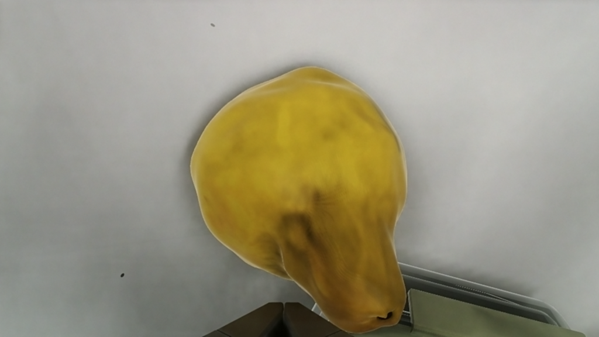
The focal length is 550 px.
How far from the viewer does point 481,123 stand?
215mm

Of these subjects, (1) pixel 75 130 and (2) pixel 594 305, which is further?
(2) pixel 594 305

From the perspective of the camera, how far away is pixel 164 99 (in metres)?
0.209

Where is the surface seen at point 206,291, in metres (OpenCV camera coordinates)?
(-0.045, 0.060, 0.266)

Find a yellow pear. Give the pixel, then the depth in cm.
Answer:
(285,183), 15.9 cm

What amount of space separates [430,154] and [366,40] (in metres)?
0.056

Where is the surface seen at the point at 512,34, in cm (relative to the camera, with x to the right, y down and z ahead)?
(7.6, -4.8, 19.5)

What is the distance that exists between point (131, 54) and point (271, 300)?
136mm

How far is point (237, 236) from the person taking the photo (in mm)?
171

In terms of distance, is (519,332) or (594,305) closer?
(519,332)

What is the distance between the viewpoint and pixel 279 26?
0.194m

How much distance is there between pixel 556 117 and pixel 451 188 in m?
0.049

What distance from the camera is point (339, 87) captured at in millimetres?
179

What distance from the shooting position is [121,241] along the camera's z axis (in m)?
0.249

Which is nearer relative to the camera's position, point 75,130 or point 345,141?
point 345,141

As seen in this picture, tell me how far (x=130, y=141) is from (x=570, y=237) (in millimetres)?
197

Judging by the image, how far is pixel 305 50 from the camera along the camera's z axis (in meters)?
0.199

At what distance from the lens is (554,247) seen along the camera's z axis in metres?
0.251
